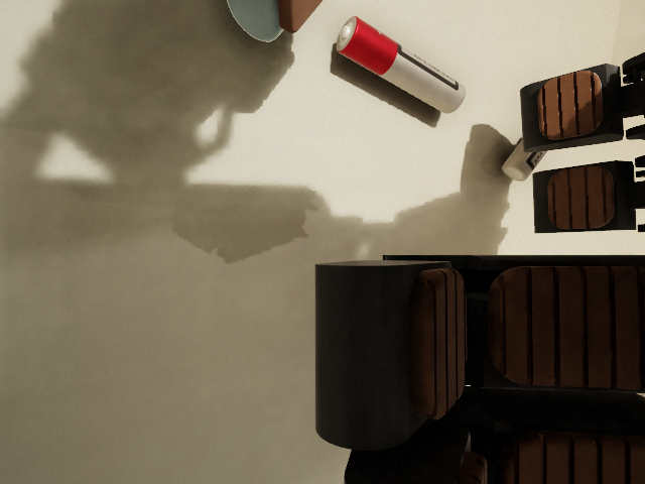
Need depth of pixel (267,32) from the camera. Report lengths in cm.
I'd say 8.5 cm.
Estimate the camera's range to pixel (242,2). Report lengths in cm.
The camera is 8.2 cm from pixel (242,2).
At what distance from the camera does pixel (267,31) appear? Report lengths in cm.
Estimated at 8.5 cm.
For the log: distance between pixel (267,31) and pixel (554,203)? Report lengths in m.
0.095 m
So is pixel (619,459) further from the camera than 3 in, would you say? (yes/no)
no
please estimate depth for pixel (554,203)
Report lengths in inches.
It's 4.7 in away.
